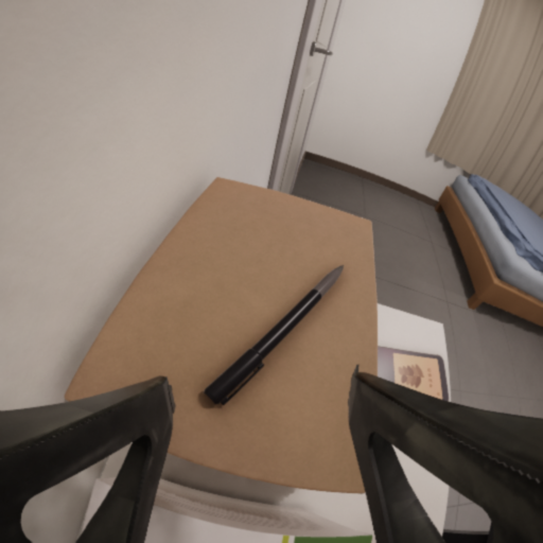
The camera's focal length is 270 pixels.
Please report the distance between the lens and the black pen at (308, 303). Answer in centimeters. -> roughly 17.5 cm
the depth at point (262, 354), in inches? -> roughly 5.8 in
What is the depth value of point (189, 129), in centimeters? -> roughly 20.3 cm
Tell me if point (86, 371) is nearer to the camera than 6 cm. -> no
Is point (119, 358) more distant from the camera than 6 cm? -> yes
